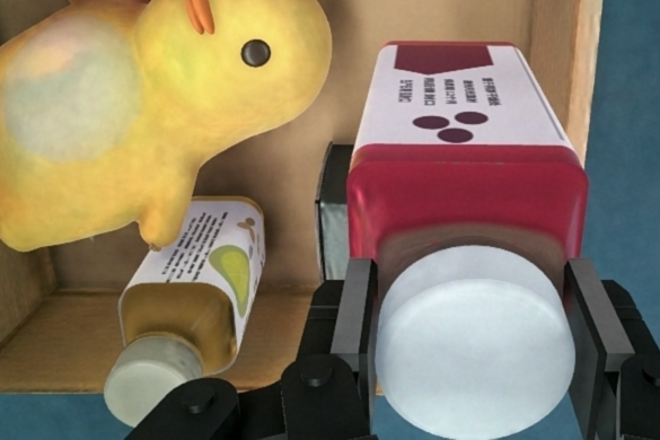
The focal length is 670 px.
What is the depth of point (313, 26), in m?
0.346
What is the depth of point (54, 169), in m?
0.333
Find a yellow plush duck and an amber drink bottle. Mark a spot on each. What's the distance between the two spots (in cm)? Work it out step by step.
Yellow plush duck: at (211, 41), depth: about 32.2 cm
Amber drink bottle: at (169, 295), depth: about 34.8 cm
Gap across the image: about 12.9 cm
Depth gap = 34.8 - 32.2 = 2.6 cm
Total distance = sqrt(gap across the image^2 + depth gap^2) = sqrt(12.9^2 + 2.6^2) = 13.2 cm
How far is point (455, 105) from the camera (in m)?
0.197
